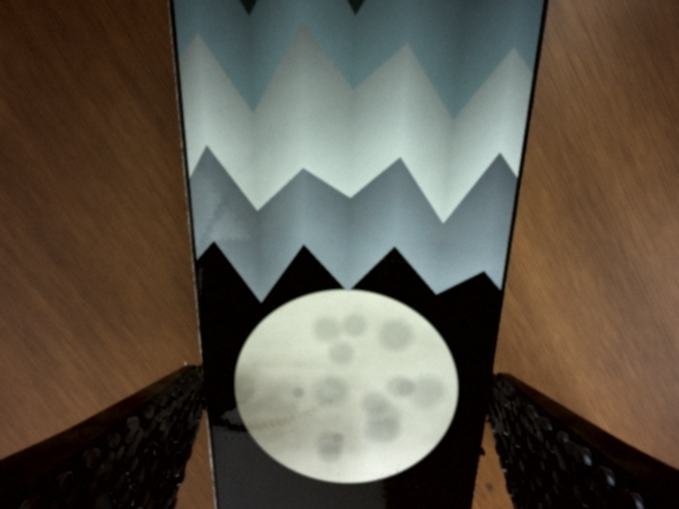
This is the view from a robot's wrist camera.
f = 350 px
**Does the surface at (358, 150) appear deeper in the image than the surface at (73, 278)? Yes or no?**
No.

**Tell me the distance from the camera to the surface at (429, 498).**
Approx. 0.096 m.

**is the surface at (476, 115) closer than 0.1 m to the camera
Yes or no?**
Yes.

